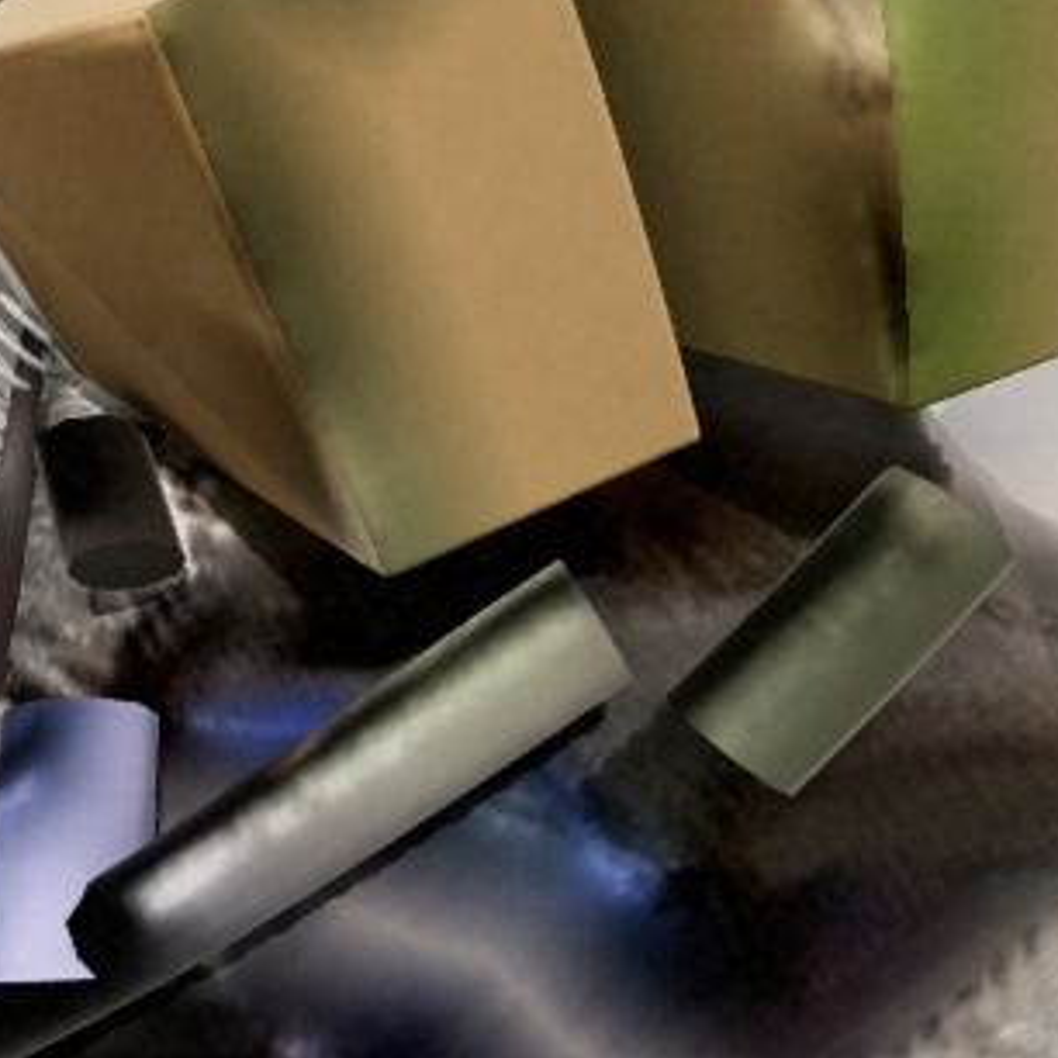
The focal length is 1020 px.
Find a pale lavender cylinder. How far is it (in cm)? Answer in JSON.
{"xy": [60, 814], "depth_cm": 10.9}
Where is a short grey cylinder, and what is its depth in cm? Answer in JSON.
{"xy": [814, 689], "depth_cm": 7.5}
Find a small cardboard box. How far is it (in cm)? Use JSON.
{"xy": [575, 143], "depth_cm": 8.1}
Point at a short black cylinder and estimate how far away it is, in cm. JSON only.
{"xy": [98, 478], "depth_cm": 12.2}
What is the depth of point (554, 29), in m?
0.077
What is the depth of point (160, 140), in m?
0.085
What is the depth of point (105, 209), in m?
0.100
